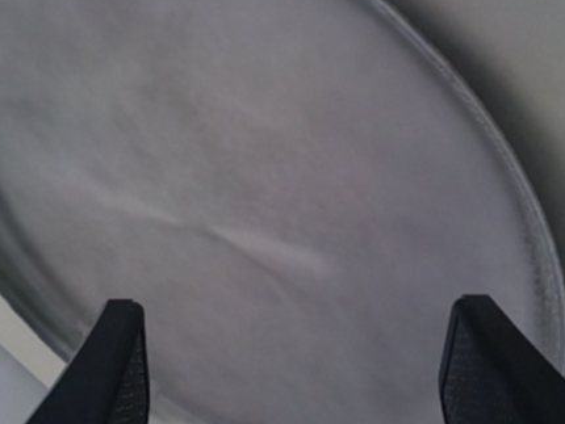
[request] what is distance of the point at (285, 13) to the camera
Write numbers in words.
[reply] twenty centimetres
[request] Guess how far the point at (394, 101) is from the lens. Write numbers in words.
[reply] twenty centimetres
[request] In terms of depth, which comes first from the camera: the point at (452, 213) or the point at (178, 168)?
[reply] the point at (452, 213)
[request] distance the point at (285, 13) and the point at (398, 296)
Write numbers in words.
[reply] ten centimetres
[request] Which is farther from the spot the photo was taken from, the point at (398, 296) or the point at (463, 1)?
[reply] the point at (398, 296)
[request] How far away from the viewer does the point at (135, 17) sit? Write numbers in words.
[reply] twenty-three centimetres
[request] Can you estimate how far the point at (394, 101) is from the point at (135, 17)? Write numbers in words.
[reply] eight centimetres
